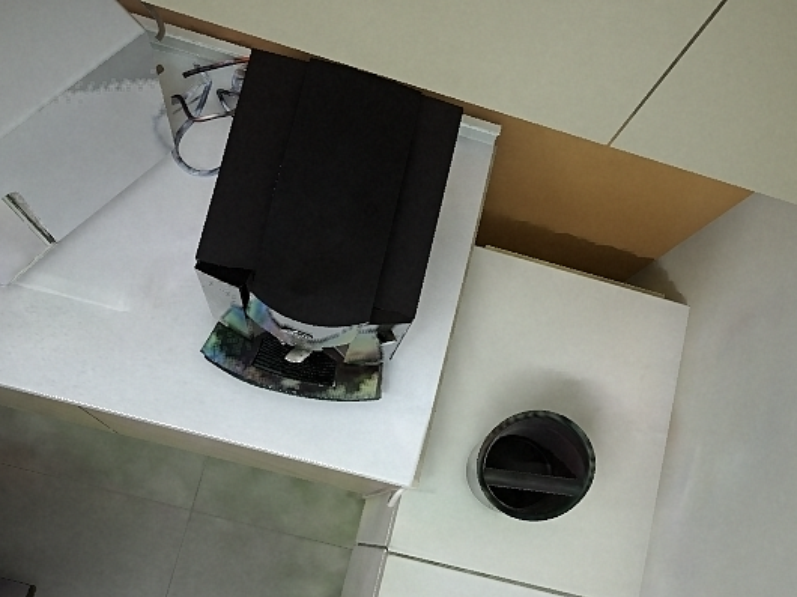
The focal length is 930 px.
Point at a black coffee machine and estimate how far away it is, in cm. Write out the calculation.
Pixel: (357, 241)
Edges: (210, 203), (428, 258)
Span in the image = sqrt((428 - 210)^2 + (258 - 203)^2) = 225 px
Real span ≈ 28.4 cm
Distance = focal length * real span / span in the image = 930 * 28.4 / 225 = 117.4 cm
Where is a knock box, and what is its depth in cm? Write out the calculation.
Pixel: (557, 465)
Edges: (477, 466), (595, 466)
Span in the image = 595 - 477 = 118 px
Real span ≈ 19.1 cm
Distance = focal length * real span / span in the image = 930 * 19.1 / 118 = 150.5 cm
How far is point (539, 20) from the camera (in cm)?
71.6
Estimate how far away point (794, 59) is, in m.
0.691
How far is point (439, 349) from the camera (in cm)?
150.5
